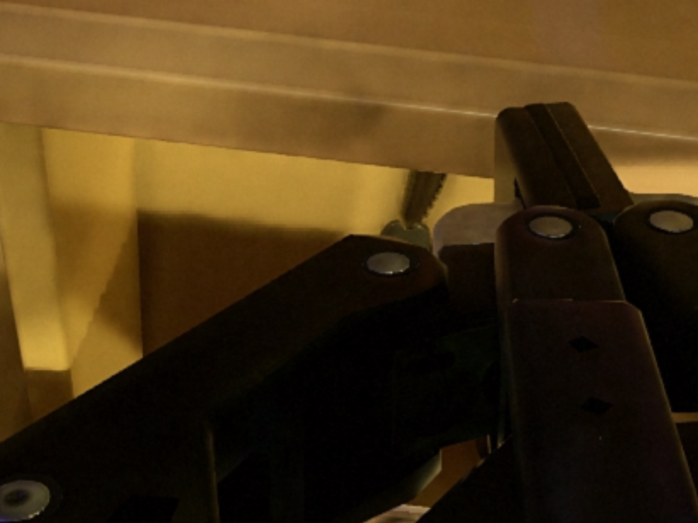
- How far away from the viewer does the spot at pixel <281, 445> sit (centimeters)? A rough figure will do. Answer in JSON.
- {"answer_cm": 11}
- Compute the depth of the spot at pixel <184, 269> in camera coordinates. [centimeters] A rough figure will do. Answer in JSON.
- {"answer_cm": 43}
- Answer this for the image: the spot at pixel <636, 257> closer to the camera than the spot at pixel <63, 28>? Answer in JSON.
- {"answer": true}
